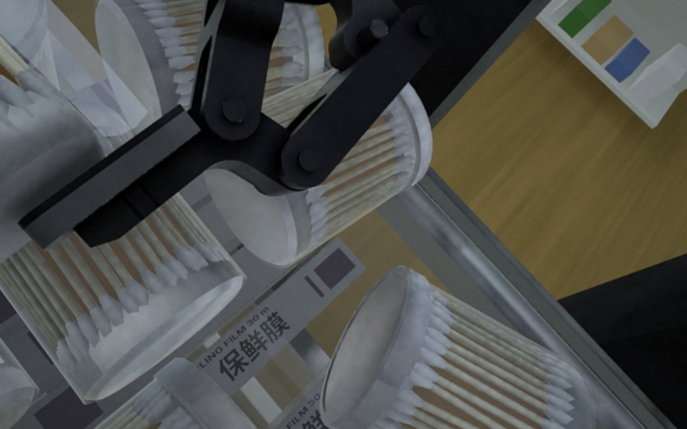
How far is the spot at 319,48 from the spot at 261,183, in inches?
3.8 inches.
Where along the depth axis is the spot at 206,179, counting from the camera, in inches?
7.6 inches.
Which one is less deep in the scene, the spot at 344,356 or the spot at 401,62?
The spot at 401,62.
